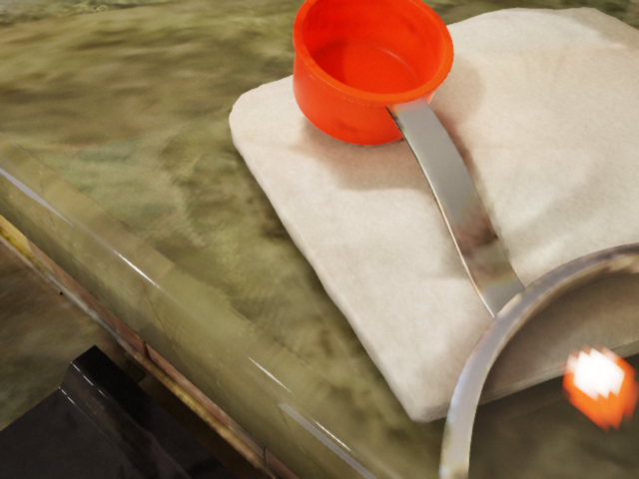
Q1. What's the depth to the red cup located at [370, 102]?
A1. 210 mm

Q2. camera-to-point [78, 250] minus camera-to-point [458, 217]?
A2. 34 mm

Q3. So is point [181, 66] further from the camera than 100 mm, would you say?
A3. yep

